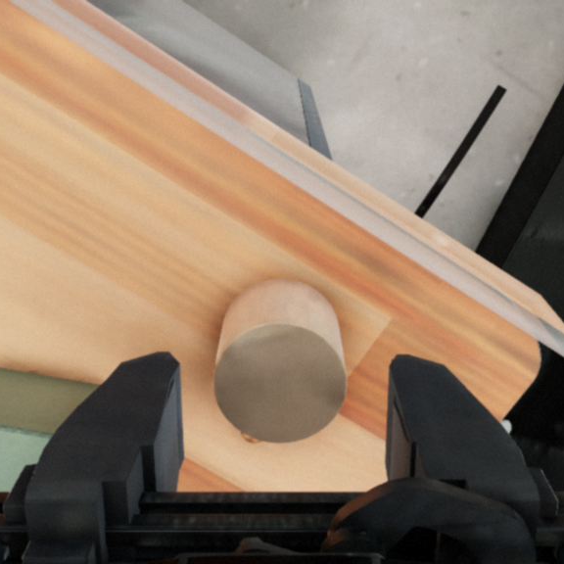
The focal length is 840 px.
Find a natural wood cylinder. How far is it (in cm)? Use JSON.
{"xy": [282, 398], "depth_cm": 18.2}
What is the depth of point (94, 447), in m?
0.133
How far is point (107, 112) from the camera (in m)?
0.191
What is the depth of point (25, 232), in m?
0.200
